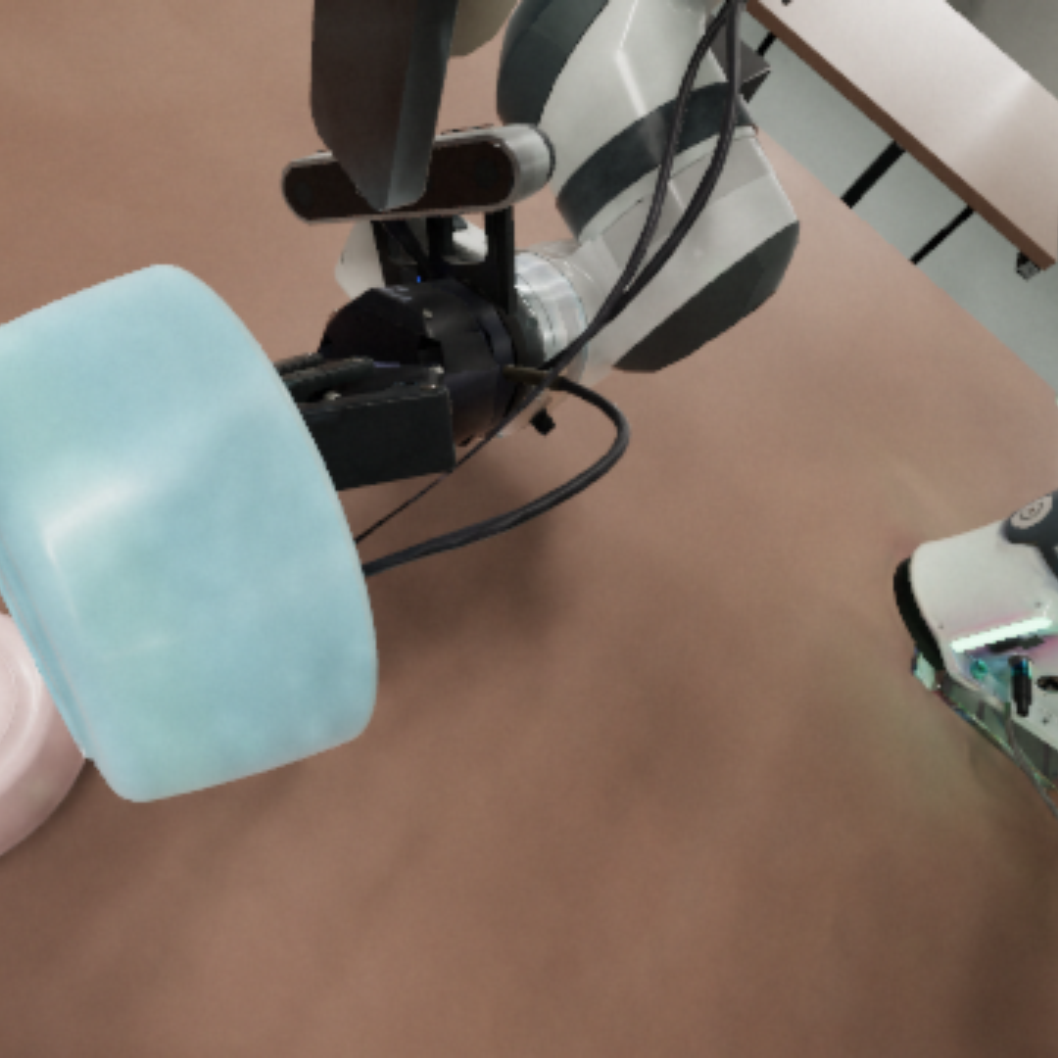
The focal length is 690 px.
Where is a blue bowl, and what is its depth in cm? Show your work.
Position in the image: (257, 618)
Opposite edges: (58, 299), (271, 769)
Apparent size = sqrt((271 - 58)^2 + (769 - 299)^2) = 516 px
Physical size ≈ 9.7 cm
Distance from the camera = focal length * physical size / apparent size = 690 * 9.7 / 516 = 13.0 cm
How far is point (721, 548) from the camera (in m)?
0.589
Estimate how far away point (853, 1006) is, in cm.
43.3
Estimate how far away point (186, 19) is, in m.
0.632
